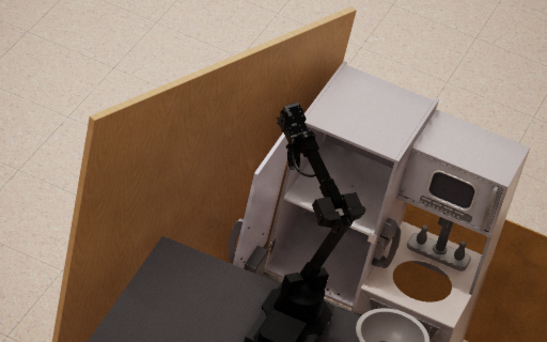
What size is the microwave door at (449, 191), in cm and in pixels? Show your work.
Physical span ≈ 23.7 cm
Edge pixels: (404, 173), (495, 210)
Span in the image = sqrt((495 - 404)^2 + (210 - 173)^2) = 98 px
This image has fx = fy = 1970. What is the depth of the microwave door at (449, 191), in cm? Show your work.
Depth = focal length * physical span / span in the image = 1970 * 23.7 / 98 = 476.4 cm
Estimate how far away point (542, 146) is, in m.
6.225
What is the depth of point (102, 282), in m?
4.683
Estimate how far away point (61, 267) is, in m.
5.371
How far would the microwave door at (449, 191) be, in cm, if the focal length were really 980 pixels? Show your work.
Depth = focal length * physical span / span in the image = 980 * 23.7 / 98 = 237.0 cm
